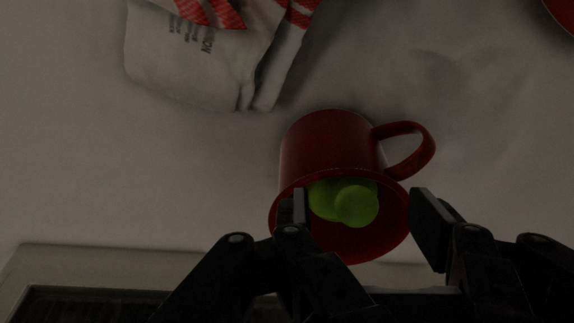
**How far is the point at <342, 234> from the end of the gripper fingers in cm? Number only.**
10.0

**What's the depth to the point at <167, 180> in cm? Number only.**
30.7

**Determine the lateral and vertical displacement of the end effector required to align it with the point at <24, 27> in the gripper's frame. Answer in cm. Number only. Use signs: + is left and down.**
[+20.2, -8.5]

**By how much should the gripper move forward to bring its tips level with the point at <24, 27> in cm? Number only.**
8.5

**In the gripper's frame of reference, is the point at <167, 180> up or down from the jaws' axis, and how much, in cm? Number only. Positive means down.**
+4.0

